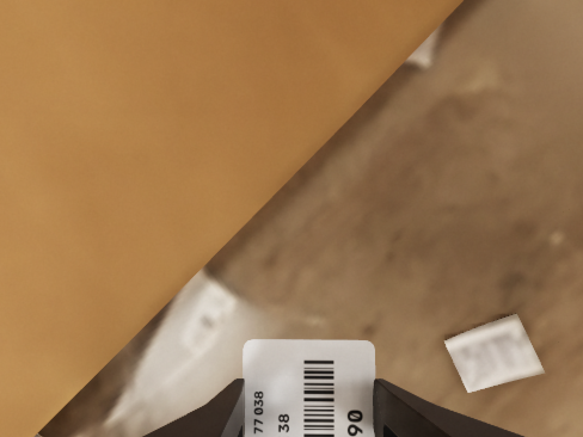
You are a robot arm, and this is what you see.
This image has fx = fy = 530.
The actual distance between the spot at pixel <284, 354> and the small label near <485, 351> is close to 158 mm.
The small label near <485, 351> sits 278 mm from the camera.
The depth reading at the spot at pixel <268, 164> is 160 mm.
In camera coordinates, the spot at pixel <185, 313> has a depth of 277 mm.
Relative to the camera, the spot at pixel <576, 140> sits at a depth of 290 mm.
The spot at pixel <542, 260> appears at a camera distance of 285 mm.
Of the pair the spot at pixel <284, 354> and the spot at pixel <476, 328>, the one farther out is the spot at pixel <476, 328>.
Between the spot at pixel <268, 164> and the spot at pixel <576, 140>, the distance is 206 mm.
